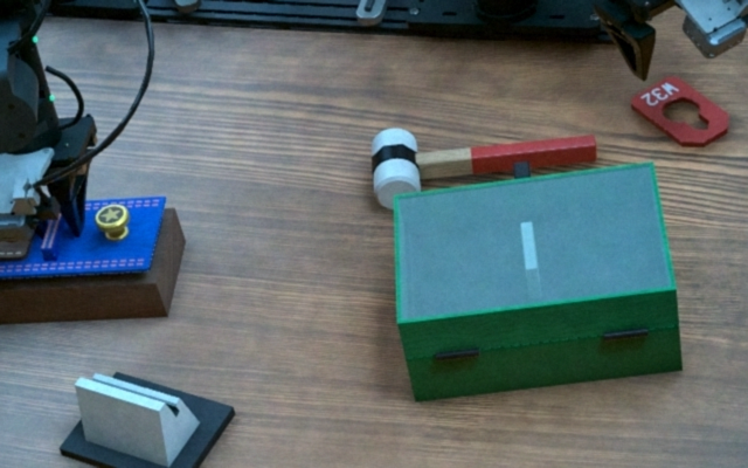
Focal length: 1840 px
**Estimate the true distance between the card stand seen at (188, 434) and the green box seen at (594, 236).
Options: 0.37 m | 0.84 m | 0.56 m | 0.25 m**
0.37 m

**How broad is the green box seen at (594, 236)?
Options: 0.14 m | 0.22 m**
0.22 m

**Give the depth of the tag seen at (673, 93) relative to the camera.
Options: 0.91 m | 6.30 m | 1.73 m | 3.30 m**
1.73 m

**To pick up the button seen at (112, 227), how wide is it across?
Options: 0.03 m | 0.07 m**
0.03 m

